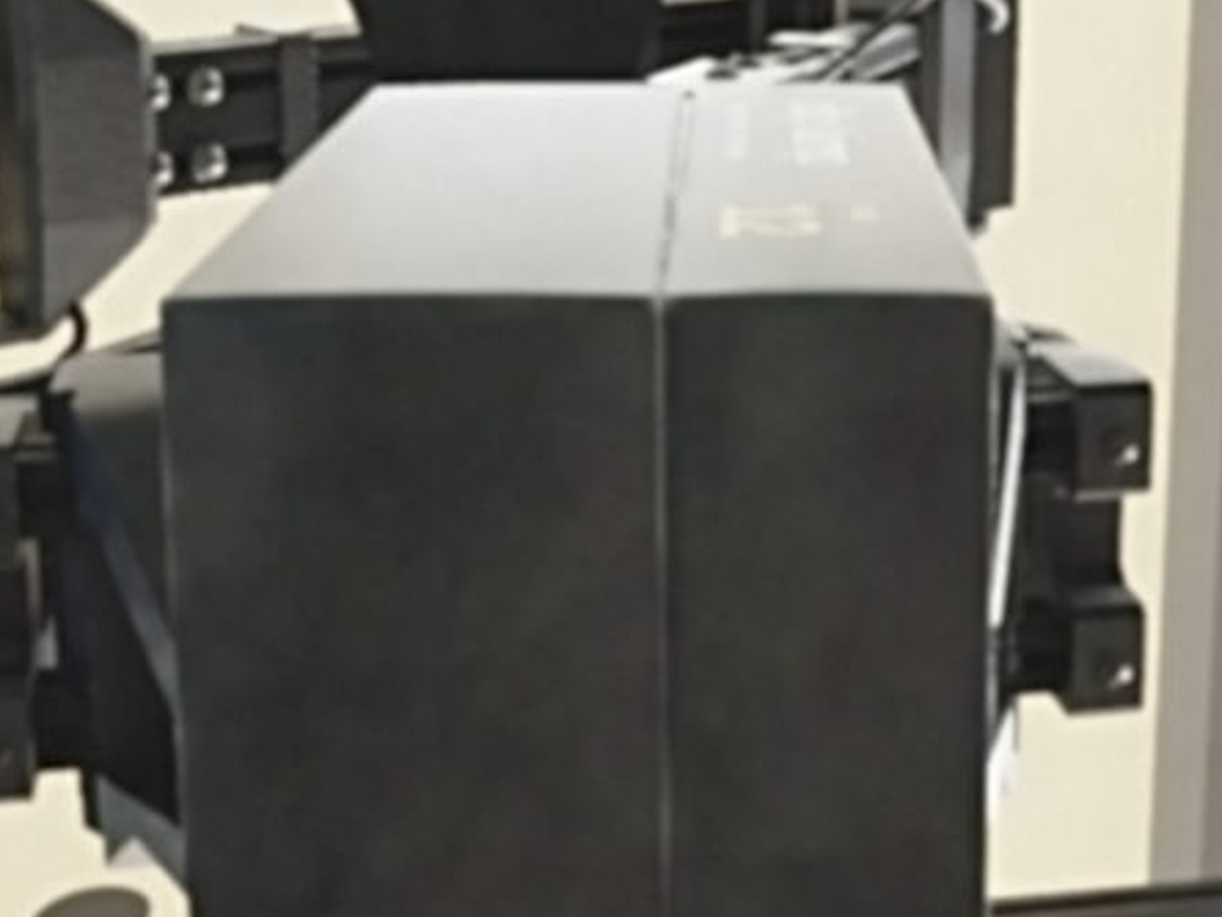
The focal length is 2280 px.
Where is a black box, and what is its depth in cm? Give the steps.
Pixel: (617, 700)
Endpoints: (182, 823), (990, 823)
Apparent size = 990 - 182 = 808 px
Physical size ~ 5.0 cm
Depth = focal length * physical size / apparent size = 2280 * 5.0 / 808 = 14.1 cm
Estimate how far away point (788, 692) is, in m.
0.140
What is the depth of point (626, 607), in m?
0.139
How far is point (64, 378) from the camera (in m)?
0.273
